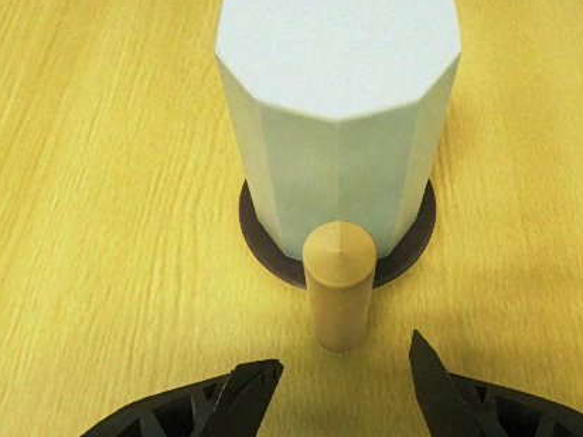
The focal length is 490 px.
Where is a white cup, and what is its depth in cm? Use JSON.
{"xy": [316, 67], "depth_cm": 14.9}
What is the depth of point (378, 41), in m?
0.153
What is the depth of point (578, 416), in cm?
8.2
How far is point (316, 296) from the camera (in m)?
0.157
